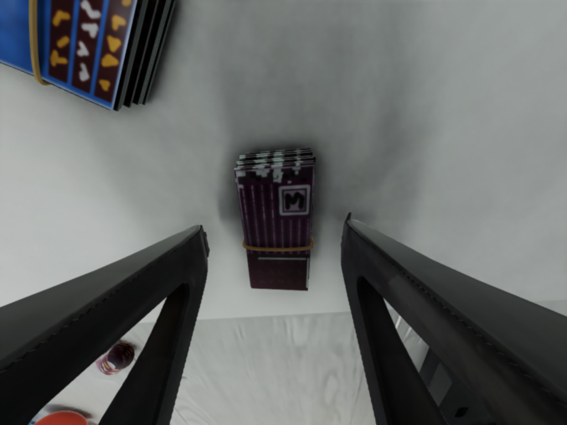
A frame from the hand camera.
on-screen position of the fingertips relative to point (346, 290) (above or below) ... above
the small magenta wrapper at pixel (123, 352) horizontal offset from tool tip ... left by 3.9 inches
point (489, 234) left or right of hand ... right
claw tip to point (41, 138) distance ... 3.2 inches
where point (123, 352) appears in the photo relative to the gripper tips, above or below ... below
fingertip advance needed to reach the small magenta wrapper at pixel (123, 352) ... 0.5 inches
